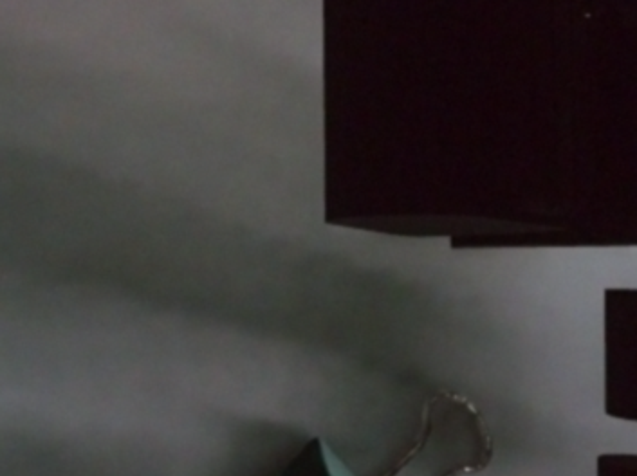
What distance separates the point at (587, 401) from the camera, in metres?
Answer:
0.156 m.
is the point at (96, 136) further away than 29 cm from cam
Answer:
No.
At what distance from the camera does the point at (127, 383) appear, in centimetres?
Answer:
12.0 cm.
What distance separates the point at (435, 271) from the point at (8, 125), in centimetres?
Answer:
8.3 cm.
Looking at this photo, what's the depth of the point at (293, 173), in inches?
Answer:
5.4 in.
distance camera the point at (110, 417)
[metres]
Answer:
0.118 m.
